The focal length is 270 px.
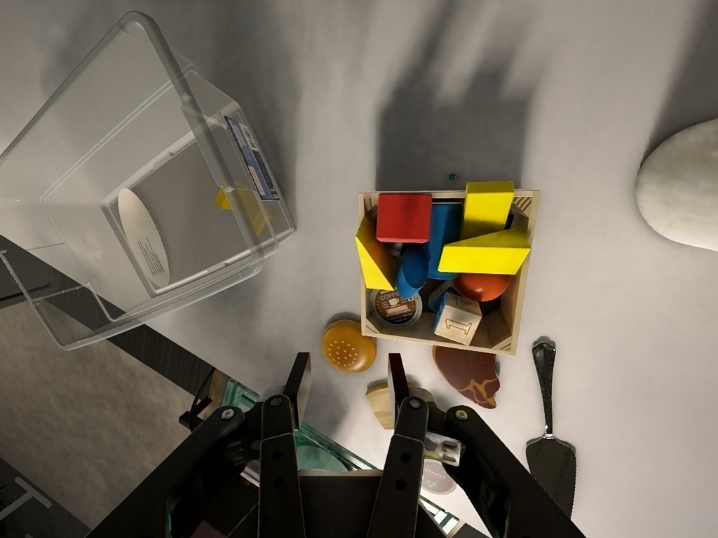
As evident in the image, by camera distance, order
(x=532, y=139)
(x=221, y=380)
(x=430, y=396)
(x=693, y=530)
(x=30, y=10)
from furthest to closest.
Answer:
(x=221, y=380) > (x=30, y=10) > (x=693, y=530) > (x=532, y=139) > (x=430, y=396)

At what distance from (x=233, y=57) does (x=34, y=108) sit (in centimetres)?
34.7

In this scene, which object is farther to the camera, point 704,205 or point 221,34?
point 221,34

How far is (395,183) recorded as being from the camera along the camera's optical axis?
0.274 m

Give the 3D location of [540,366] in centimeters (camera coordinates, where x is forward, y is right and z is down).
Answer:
(27.8, 18.5, 10.0)

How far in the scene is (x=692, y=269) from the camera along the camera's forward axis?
8.82 inches

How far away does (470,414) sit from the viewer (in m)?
0.114

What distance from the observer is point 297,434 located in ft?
1.790

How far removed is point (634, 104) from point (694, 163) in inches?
2.81

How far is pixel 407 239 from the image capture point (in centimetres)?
20.4

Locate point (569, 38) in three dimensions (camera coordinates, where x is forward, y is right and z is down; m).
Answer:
(0.208, 0.160, -0.176)

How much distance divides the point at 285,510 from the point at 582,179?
0.295 m

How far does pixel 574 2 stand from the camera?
0.202m

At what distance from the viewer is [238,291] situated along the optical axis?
37.2 cm

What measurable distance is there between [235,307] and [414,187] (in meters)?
0.286

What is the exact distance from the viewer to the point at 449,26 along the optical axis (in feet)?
0.745

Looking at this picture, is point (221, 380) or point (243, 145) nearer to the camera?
point (243, 145)
